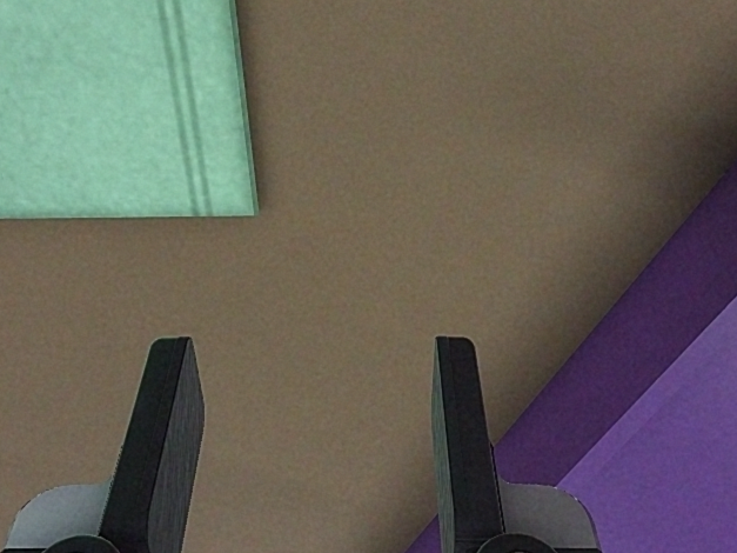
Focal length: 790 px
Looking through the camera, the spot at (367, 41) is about 0.212 meters away.
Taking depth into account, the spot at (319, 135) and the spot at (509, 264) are 0.077 meters apart.
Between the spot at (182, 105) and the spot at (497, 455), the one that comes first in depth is the spot at (182, 105).
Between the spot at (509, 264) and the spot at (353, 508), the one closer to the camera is the spot at (509, 264).
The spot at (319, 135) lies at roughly 0.230 meters from the camera.
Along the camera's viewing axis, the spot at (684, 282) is 0.238 meters out.
